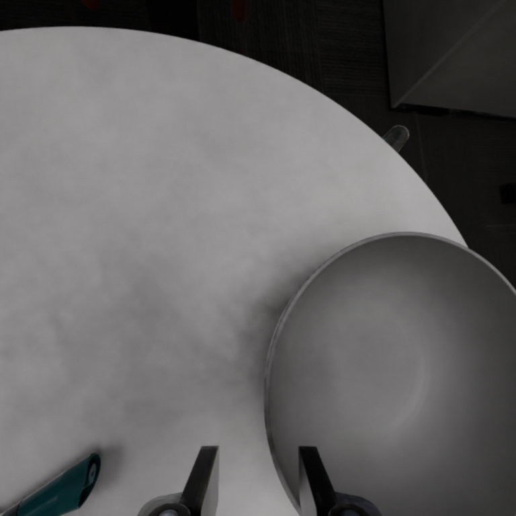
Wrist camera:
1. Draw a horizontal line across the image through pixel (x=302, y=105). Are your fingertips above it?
no
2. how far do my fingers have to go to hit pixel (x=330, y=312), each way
right by 5.3 cm; up by 5.9 cm; forward by 8.8 cm
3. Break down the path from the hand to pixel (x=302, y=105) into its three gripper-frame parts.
right by 3.6 cm; up by 22.7 cm; forward by 8.7 cm
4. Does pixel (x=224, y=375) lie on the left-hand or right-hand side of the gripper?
left
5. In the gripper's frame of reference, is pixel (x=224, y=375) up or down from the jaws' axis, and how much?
up by 1.7 cm
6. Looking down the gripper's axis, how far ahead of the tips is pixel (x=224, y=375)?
7.9 cm
